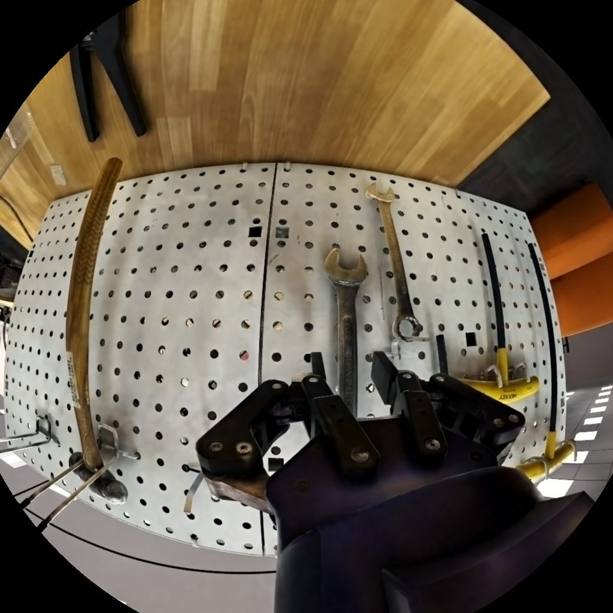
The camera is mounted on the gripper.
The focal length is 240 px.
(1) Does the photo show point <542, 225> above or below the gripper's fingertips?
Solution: above
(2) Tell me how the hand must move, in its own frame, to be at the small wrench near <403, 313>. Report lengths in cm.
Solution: 4.6cm to the right; 3.2cm up; 1.6cm forward
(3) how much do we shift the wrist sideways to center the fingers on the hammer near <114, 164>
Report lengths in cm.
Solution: 20.9cm to the left
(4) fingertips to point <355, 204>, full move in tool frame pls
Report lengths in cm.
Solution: 2.5cm to the right; 12.8cm up; 10.2cm forward
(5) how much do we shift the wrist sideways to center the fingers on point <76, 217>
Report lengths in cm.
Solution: 35.4cm to the left
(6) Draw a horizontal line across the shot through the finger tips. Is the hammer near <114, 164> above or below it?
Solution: above
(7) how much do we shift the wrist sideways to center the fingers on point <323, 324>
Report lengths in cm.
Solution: 1.4cm to the left
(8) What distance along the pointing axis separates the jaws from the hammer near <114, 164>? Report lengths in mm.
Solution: 22mm
